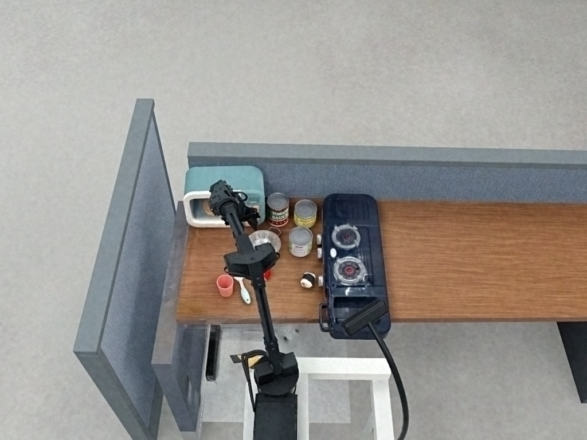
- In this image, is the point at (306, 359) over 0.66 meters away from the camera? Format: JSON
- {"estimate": true}
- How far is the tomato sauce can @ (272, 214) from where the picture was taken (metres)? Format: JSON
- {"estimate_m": 1.60}
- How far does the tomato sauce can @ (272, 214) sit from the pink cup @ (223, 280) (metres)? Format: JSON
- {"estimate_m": 0.24}
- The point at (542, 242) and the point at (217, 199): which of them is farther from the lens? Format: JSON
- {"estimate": "point at (542, 242)"}
